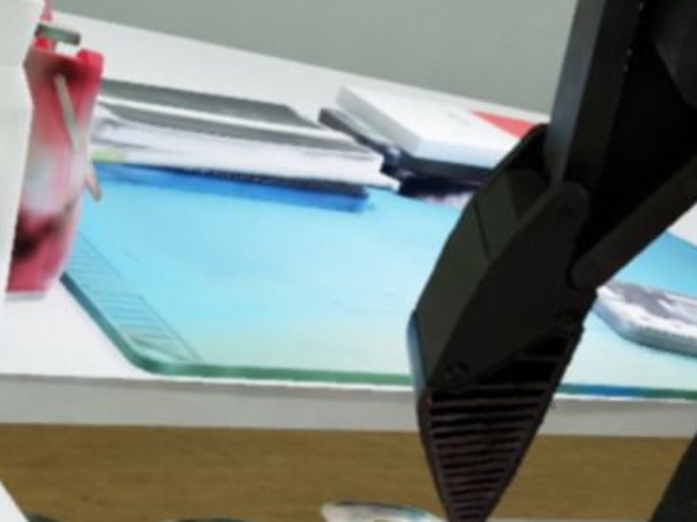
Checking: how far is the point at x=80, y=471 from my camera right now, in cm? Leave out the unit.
56.8
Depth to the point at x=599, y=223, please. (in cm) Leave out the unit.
28.6
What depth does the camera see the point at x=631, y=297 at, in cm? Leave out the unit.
67.0
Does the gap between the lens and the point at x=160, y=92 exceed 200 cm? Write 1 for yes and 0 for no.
0
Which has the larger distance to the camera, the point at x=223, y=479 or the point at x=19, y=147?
point at x=223, y=479
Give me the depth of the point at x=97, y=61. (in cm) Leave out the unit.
46.2
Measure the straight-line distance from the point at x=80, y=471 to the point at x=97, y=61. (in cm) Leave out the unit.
18.2
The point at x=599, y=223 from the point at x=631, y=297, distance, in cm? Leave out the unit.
39.3
